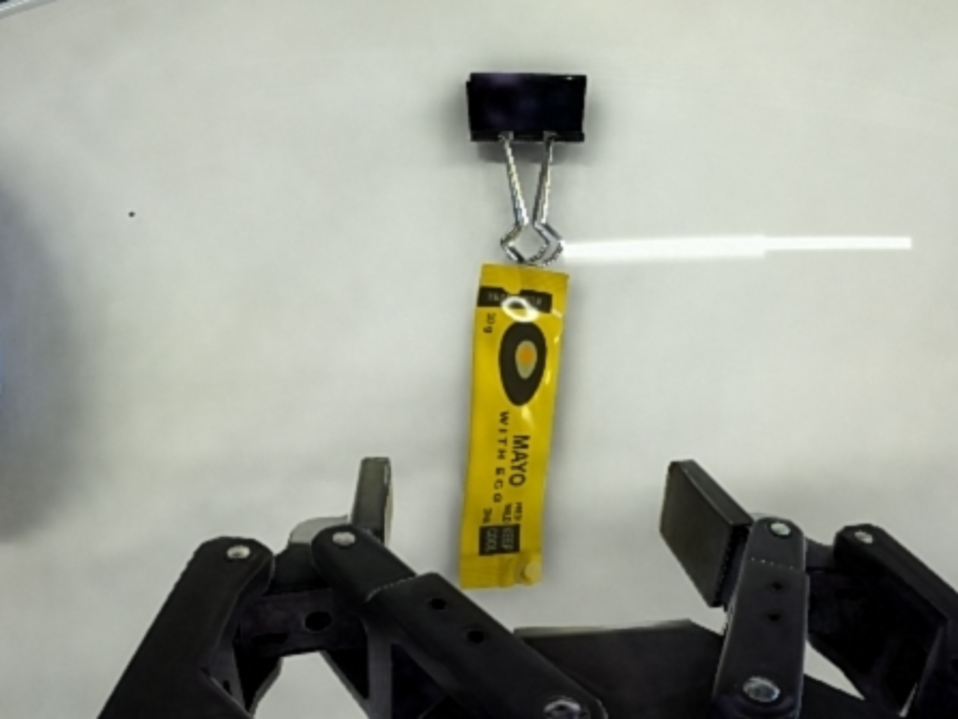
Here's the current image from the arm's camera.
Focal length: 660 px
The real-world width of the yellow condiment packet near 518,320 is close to 0.025 meters.
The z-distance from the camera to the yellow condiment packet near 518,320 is 0.196 meters.
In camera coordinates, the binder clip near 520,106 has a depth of 0.173 meters.
